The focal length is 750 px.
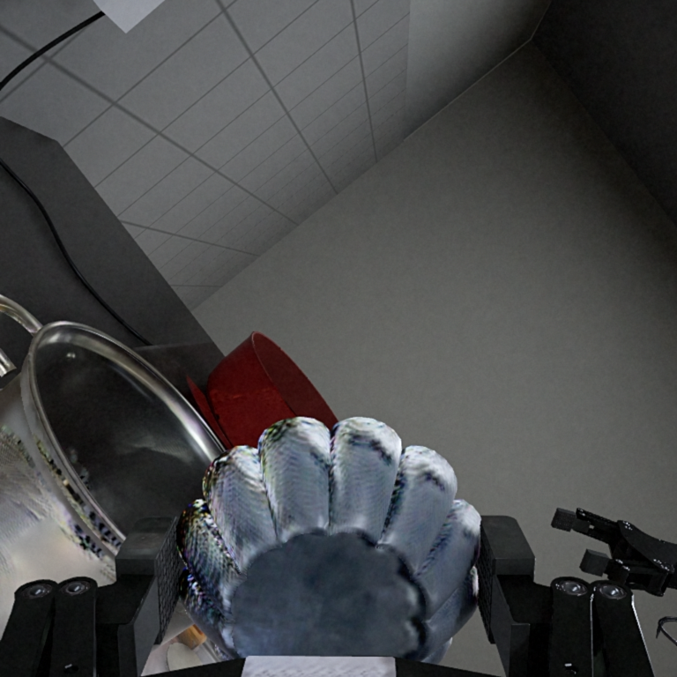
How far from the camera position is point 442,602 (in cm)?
13.8

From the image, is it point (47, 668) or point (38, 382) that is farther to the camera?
point (38, 382)

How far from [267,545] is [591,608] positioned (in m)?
0.06

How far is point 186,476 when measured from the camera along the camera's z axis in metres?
0.53

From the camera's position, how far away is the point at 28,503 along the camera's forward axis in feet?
1.18

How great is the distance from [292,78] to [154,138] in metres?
0.41

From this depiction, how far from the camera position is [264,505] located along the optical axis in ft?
0.45

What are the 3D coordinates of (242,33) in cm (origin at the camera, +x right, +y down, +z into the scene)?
(-17.4, -55.4, 136.3)

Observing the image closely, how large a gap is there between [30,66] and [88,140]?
1.019 ft

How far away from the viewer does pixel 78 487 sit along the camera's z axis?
1.130 ft

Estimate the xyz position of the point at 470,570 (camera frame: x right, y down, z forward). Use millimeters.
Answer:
(26, 46, 149)

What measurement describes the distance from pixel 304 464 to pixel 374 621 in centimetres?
3.1

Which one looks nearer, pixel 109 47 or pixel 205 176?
pixel 109 47

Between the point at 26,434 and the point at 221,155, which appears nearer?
the point at 26,434

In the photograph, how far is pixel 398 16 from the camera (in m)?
1.88

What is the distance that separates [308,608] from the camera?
0.13 metres

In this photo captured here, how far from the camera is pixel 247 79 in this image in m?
1.57
